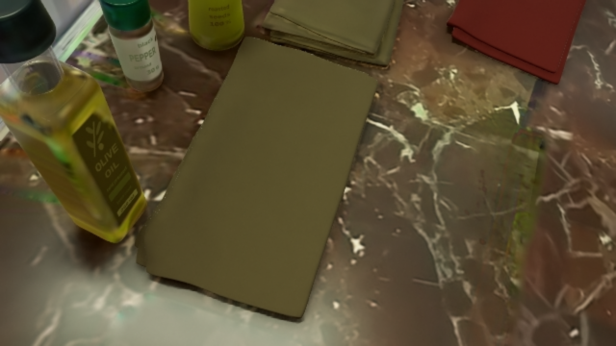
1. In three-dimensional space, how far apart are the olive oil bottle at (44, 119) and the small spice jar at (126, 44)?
168 millimetres
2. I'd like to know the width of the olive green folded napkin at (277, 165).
133 millimetres
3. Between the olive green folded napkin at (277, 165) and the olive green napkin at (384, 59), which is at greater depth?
the olive green napkin
